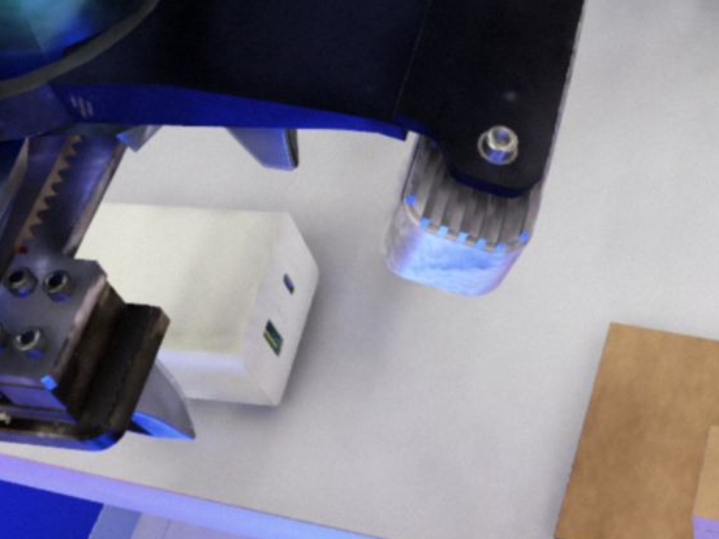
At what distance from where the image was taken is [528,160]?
0.645 ft

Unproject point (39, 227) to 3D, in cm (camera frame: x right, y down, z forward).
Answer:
(-5.6, -0.8, 22.4)

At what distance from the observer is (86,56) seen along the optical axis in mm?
210

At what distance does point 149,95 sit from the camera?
206 millimetres

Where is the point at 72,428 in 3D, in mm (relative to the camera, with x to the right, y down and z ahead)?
(-48, 27, 217)

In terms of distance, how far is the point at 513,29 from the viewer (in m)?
0.21

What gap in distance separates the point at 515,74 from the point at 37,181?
0.09 m

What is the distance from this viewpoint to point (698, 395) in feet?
0.96

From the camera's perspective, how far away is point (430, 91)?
20.0 centimetres

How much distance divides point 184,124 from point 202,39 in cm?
1.5

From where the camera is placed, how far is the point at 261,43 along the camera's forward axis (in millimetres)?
207

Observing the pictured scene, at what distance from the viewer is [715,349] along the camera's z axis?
0.30 meters

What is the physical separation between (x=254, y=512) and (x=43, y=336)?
0.12m

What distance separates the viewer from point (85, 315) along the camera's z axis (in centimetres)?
21.3

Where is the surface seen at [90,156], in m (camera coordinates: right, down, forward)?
(-0.049, -0.021, 0.231)
